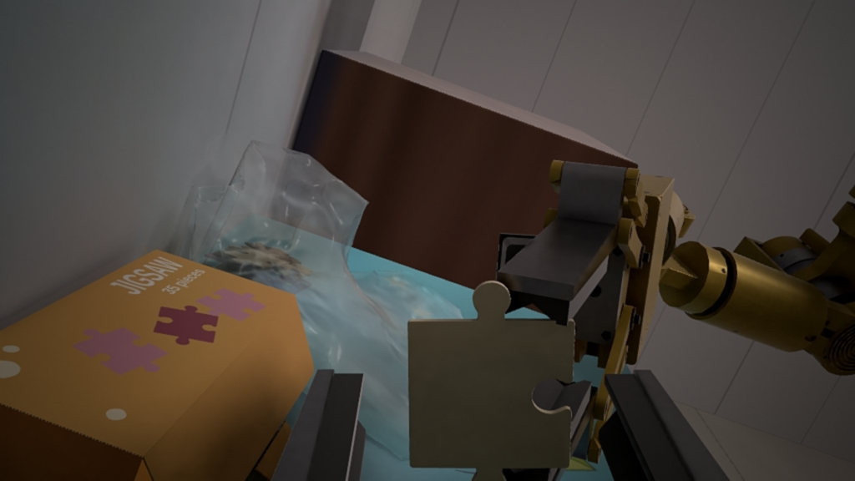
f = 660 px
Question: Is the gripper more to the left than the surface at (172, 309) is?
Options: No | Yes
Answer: No

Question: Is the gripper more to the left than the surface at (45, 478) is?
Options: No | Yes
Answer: No

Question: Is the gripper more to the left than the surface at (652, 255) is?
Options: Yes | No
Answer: Yes

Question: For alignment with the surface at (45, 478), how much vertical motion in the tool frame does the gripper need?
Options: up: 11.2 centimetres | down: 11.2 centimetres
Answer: down: 11.2 centimetres

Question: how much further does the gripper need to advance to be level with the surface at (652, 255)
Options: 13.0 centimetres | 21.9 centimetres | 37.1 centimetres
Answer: 13.0 centimetres

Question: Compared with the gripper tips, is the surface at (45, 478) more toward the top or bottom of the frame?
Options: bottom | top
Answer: bottom

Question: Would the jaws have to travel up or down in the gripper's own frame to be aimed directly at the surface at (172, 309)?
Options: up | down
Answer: down

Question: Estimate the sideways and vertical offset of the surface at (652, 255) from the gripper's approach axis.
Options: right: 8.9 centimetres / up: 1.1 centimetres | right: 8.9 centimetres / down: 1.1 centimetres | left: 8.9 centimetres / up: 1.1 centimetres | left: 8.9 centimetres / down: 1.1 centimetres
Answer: right: 8.9 centimetres / down: 1.1 centimetres

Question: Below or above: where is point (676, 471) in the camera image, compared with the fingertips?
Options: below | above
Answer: below

